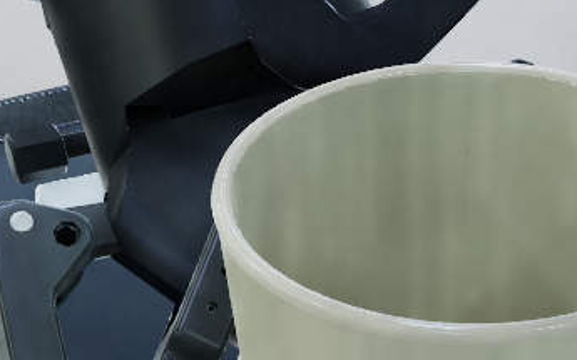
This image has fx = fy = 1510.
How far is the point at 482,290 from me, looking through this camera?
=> 32.1 cm
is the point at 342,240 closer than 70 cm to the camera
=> yep
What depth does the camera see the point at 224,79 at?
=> 33.2 cm
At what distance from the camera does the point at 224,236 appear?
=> 25.1 cm
